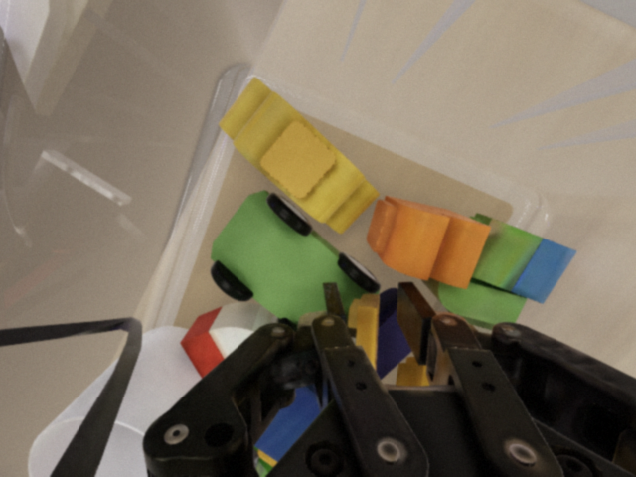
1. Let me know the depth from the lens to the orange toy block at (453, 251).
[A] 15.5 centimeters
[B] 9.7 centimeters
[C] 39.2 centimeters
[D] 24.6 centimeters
A
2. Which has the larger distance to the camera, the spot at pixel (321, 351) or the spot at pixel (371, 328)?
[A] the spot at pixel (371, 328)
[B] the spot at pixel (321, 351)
A
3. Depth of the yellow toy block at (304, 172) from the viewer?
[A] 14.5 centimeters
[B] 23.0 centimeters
A
